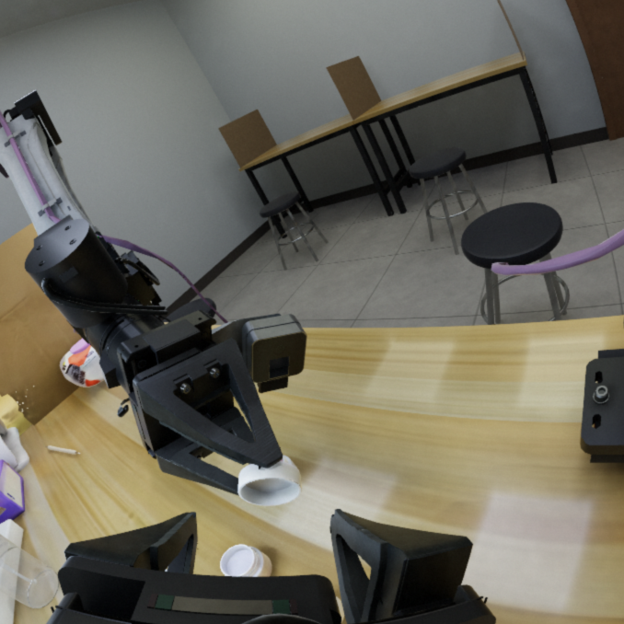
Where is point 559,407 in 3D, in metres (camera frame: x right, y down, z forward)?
(0.193, 0.079, 0.254)

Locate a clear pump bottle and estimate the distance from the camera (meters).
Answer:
[31, 576], 0.247 meters

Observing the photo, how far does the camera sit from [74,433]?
53.7cm

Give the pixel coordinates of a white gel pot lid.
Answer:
(267,490)

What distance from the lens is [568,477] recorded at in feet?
0.682

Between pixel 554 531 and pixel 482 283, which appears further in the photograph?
pixel 482 283

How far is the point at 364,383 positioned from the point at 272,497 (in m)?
0.200

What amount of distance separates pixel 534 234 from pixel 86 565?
43.25 inches

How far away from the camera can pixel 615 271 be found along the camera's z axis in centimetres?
120.7

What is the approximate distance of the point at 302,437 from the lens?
36.1cm

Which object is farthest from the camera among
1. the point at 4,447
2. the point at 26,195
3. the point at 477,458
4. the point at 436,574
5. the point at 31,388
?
the point at 31,388

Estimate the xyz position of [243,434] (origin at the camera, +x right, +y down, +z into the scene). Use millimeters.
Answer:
(-43, 82, 243)

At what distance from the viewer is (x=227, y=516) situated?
0.309 meters

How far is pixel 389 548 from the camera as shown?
0.329 feet

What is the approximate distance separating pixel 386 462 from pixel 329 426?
7.7 centimetres

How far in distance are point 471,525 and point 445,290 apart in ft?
5.228

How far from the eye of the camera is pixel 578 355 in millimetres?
277

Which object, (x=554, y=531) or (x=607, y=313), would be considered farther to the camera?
(x=607, y=313)

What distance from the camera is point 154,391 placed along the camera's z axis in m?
0.191
